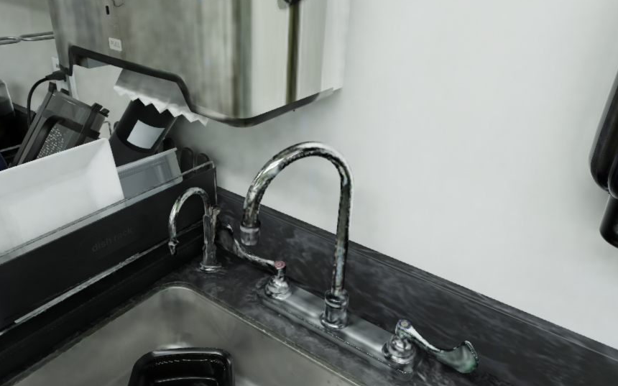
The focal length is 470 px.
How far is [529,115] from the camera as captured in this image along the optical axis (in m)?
0.506

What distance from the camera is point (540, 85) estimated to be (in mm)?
489

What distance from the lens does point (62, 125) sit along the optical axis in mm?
740

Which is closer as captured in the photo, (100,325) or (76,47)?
(76,47)

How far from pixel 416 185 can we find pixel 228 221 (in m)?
0.354

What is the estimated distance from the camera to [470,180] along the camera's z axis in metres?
0.570

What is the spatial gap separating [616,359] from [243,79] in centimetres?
50.9

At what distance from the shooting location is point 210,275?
2.561ft

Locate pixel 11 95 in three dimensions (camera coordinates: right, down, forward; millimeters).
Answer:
(-716, -234, 1144)

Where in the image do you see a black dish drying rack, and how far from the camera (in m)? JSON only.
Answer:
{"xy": [146, 235], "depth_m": 0.703}

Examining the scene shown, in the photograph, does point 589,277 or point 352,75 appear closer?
point 589,277

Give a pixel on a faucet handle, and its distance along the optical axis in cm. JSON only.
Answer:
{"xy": [466, 351], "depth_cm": 53.2}

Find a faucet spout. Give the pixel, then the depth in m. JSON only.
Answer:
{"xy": [252, 236], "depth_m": 0.517}

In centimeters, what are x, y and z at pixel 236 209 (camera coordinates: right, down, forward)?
(-12.2, 2.8, 80.1)

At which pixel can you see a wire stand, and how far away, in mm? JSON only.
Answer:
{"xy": [23, 37], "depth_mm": 699}

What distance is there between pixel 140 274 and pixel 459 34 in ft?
1.771

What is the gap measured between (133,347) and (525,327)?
22.97 inches

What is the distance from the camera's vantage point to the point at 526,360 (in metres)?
0.595

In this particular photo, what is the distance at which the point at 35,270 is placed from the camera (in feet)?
1.869

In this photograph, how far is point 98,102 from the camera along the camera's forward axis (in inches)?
37.38

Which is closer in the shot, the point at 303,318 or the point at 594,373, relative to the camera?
the point at 594,373
